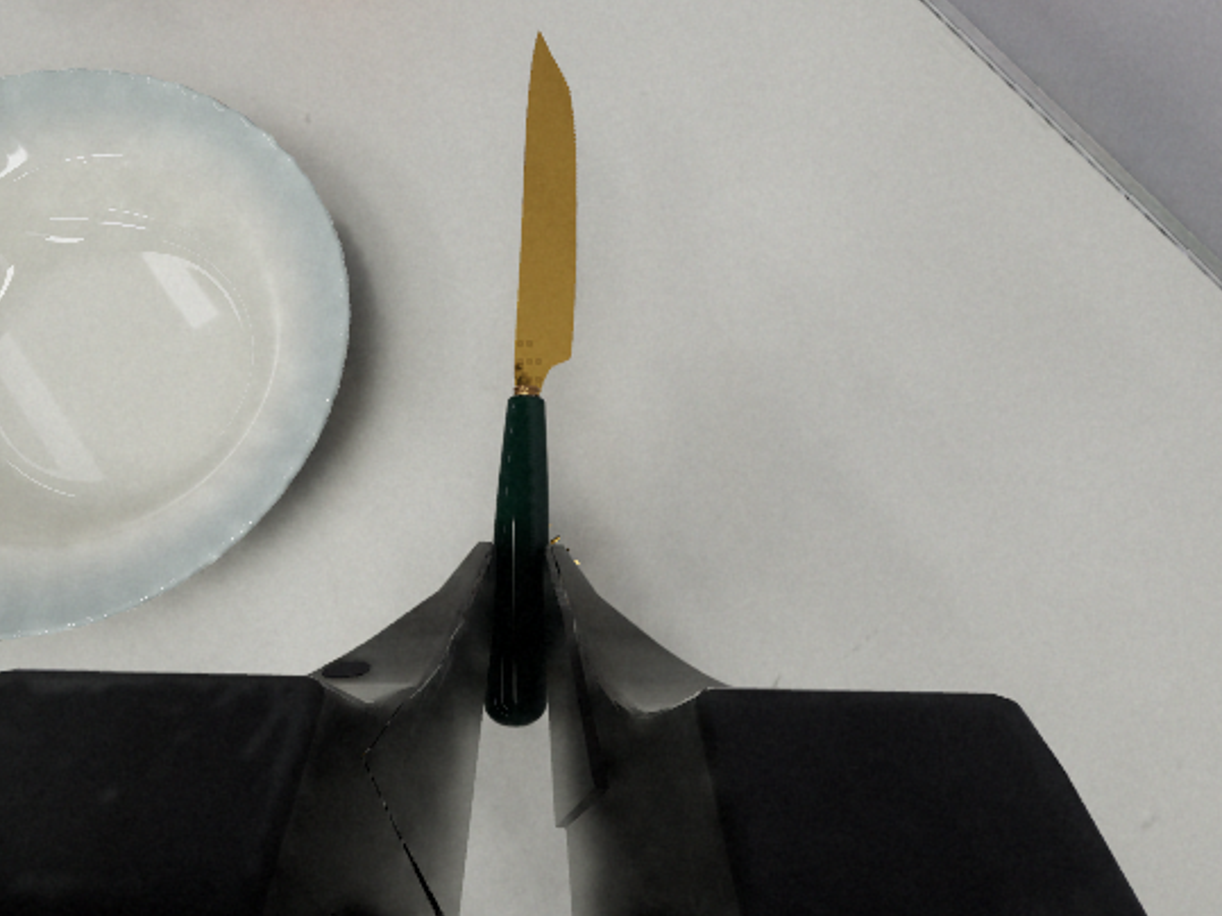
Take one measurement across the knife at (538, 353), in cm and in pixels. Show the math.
Physical size: about 19.2 cm
Opposite edges: (512, 727), (558, 68)
Size in pixels = sqrt((558 - 512)^2 + (727 - 68)^2) = 661 px
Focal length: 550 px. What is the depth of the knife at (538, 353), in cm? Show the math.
Depth = focal length * physical size / size in pixels = 550 * 19.2 / 661 = 16.0 cm
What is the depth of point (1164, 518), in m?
0.239
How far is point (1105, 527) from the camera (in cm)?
23.7
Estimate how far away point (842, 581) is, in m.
0.228
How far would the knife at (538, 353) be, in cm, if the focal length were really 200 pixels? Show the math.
Depth = focal length * physical size / size in pixels = 200 * 19.2 / 661 = 5.8 cm
